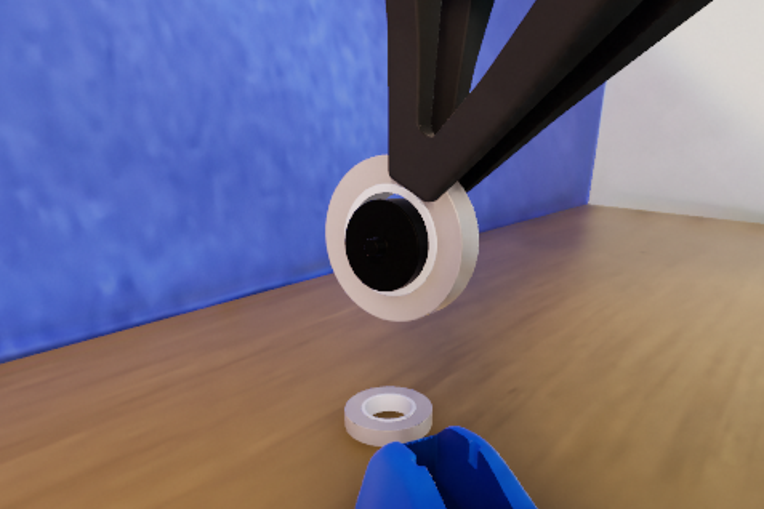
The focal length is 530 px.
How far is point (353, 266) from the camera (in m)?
0.147
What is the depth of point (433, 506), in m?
0.178
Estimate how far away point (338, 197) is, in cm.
14.8
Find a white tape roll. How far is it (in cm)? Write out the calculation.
Location: (390, 431)
Opposite edges: (344, 416), (432, 416)
Apparent size = 432 - 344 = 88 px
Physical size ~ 4.7 cm
Depth = focal length * physical size / apparent size = 530 * 4.7 / 88 = 28.3 cm
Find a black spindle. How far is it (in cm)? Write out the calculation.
Location: (388, 256)
Opposite edges: (386, 198), (386, 291)
Apparent size = 291 - 198 = 93 px
Physical size ~ 2.4 cm
Depth = focal length * physical size / apparent size = 530 * 2.4 / 93 = 13.7 cm
